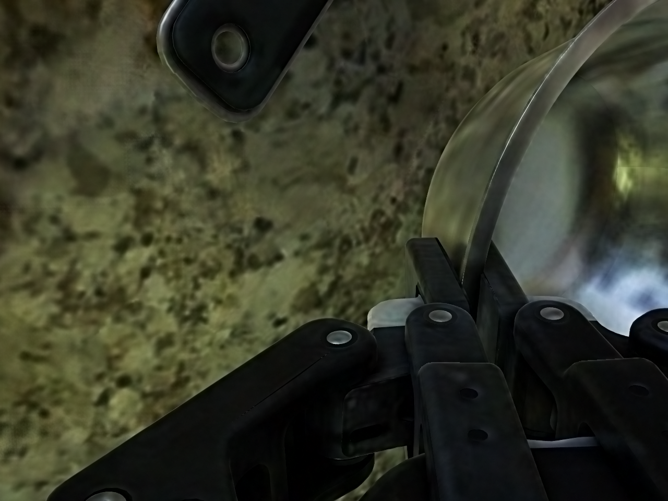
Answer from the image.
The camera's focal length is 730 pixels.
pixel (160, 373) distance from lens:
207 millimetres
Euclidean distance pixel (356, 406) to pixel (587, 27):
85 millimetres
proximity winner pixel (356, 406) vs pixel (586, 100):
pixel (356, 406)
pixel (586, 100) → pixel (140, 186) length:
134 millimetres
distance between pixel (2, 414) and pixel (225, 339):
62 millimetres
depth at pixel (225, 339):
214 millimetres
